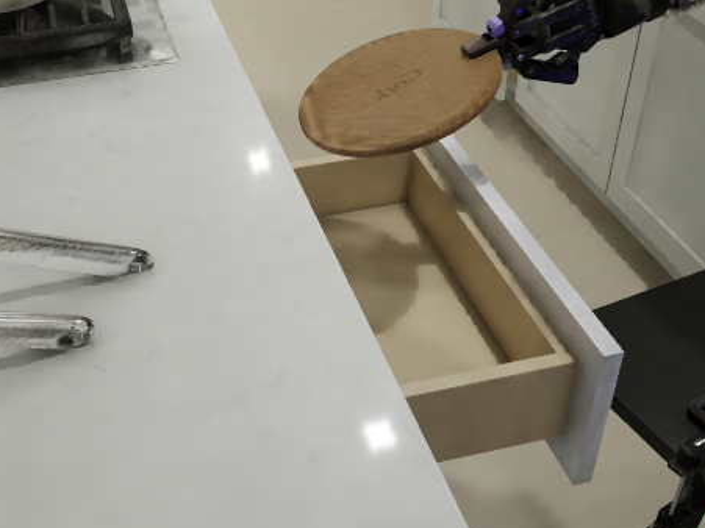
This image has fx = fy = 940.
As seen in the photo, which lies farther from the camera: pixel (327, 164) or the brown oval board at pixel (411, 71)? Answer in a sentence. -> Of pixel (327, 164) and the brown oval board at pixel (411, 71), the more distant from the viewpoint is pixel (327, 164).
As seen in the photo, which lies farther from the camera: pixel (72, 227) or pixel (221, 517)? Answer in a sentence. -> Of pixel (72, 227) and pixel (221, 517), the more distant from the viewpoint is pixel (72, 227).
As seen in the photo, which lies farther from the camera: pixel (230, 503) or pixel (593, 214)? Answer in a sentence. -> Of pixel (230, 503) and pixel (593, 214), the more distant from the viewpoint is pixel (593, 214).
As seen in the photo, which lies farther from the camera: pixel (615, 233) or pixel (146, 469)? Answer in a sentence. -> Of pixel (615, 233) and pixel (146, 469), the more distant from the viewpoint is pixel (615, 233).
